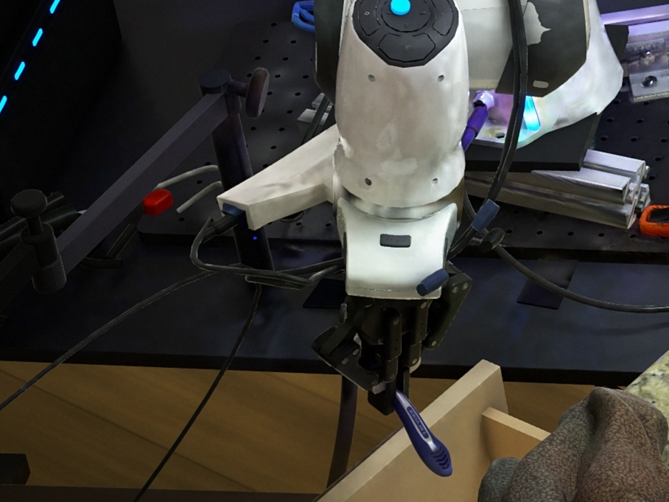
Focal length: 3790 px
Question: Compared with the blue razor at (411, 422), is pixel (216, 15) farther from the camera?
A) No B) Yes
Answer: B

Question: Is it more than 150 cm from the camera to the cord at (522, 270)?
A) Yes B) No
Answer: A

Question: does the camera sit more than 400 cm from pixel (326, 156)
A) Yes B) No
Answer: B

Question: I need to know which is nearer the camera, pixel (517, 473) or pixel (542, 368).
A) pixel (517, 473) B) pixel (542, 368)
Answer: A

